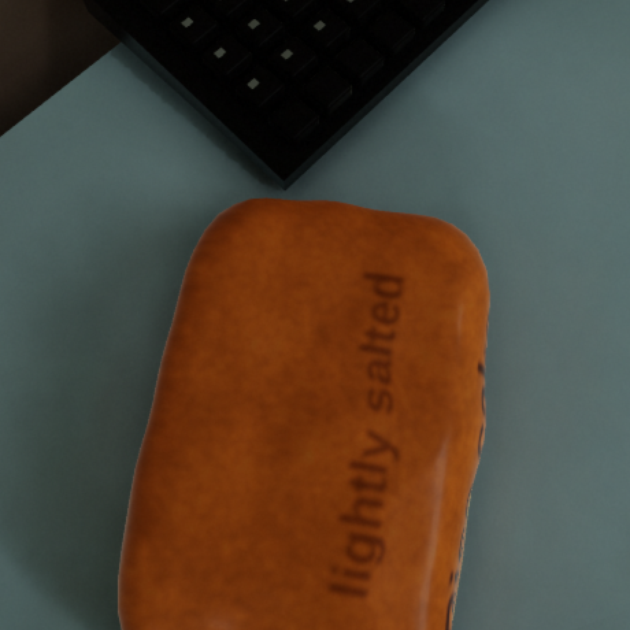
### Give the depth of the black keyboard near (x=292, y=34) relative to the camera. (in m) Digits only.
0.301

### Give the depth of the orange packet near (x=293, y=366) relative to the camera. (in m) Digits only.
0.213

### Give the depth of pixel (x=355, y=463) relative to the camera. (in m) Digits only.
0.205

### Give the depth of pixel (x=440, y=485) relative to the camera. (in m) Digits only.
0.206

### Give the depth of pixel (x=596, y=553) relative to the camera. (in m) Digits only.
0.267

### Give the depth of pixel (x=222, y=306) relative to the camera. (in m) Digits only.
0.217

